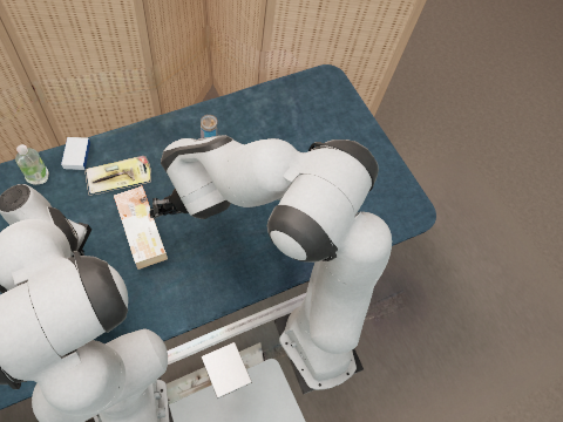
Input: I'd like the distance from the camera to pixel (262, 121). Give it in centimeters. No need to be exact. Just the number.
Output: 168
Input: How far from the clear plastic bottle seen at (28, 165) is the razor seen at (136, 170) (centimeters)? No need to be exact. Just the number.
Output: 31
Input: In three-dimensional space, how far apart are pixel (255, 181) and the box seen at (154, 253) (centimeters)? No need to be exact. Just the number.
Output: 67
Input: I'm checking: the box seen at (154, 253) further than 200 cm from the camera?
Output: No
